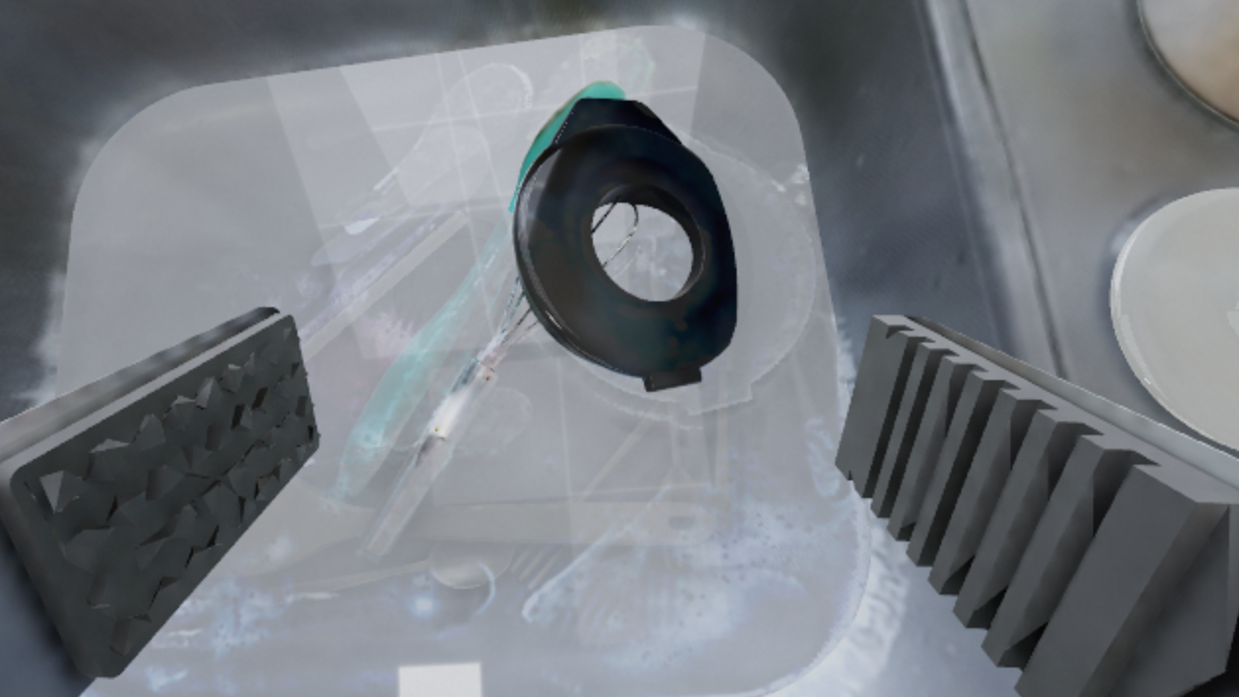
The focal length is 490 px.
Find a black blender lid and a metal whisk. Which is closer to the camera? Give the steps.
Black blender lid: at (647, 337), depth ≈ 21.2 cm
Metal whisk: at (463, 384), depth ≈ 23.6 cm
Compare the depths: 21.2 < 23.6
Closer to the camera: black blender lid
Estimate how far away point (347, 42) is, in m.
0.263
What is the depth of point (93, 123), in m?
0.271
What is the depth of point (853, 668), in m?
0.194
